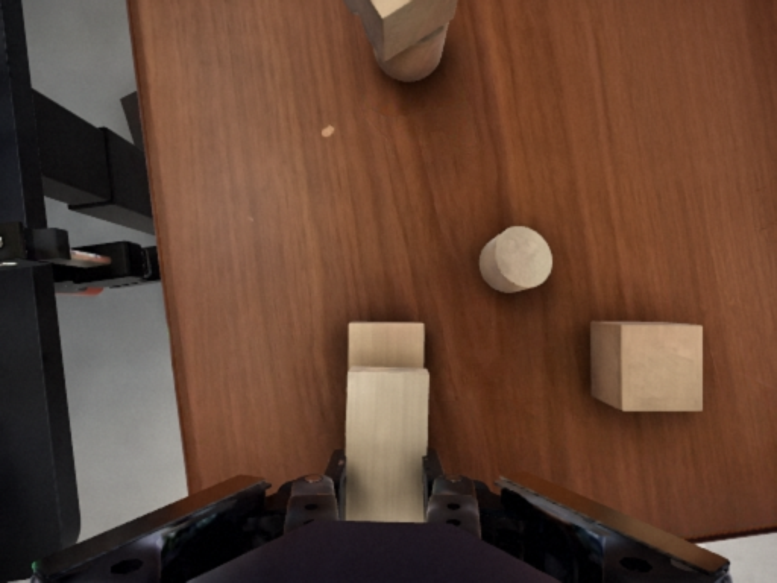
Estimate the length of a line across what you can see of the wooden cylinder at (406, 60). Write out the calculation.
Physical size ≈ 2.7 cm
Edges: (382, 69), (443, 47)
Size in pixels = √((443 − 382)² + (69 − 47)²) = 65 px
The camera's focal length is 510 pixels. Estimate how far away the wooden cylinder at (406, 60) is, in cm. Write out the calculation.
Distance = focal length × physical size ÷ size in pixels = 510 × 2.7 ÷ 65 = 21.2 cm
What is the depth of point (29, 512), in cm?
25.5
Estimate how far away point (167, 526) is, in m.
0.115
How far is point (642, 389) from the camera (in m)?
0.180
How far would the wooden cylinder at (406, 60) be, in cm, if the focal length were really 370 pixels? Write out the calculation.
Distance = focal length × physical size ÷ size in pixels = 370 × 2.7 ÷ 65 = 15.4 cm
